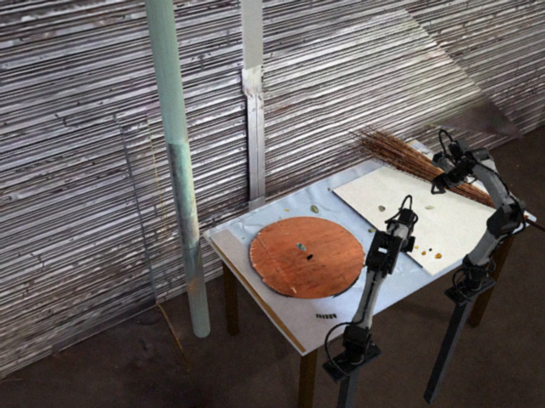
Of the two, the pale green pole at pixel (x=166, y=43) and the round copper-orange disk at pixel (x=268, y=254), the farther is the round copper-orange disk.
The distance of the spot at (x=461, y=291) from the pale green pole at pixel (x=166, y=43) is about 143 cm.
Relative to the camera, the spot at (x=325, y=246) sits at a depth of 233 cm.
